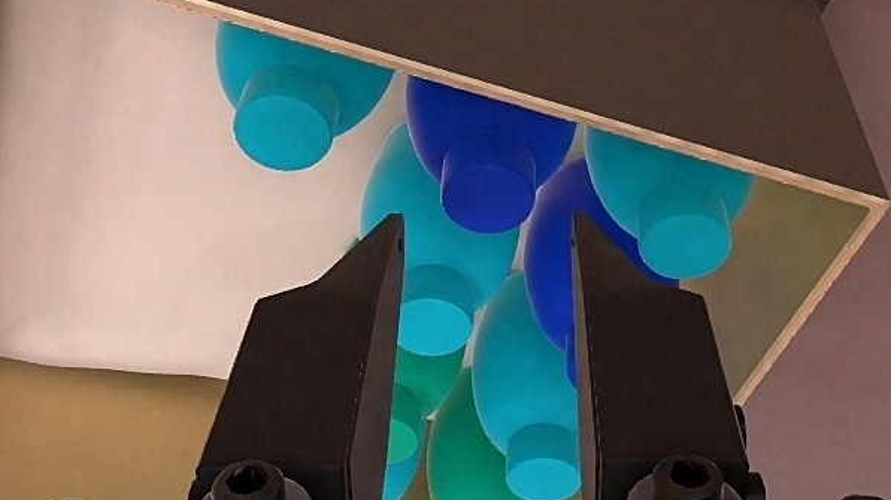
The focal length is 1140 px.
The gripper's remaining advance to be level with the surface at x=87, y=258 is 58 mm.
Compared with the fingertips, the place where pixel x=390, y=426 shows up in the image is lower.
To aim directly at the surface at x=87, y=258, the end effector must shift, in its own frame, down.
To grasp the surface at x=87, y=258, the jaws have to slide left.
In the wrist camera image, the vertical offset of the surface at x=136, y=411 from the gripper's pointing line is 71 mm down.
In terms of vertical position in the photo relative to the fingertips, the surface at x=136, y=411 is further down.
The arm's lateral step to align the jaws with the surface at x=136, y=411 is 74 mm left.
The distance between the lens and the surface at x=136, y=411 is 231 mm.
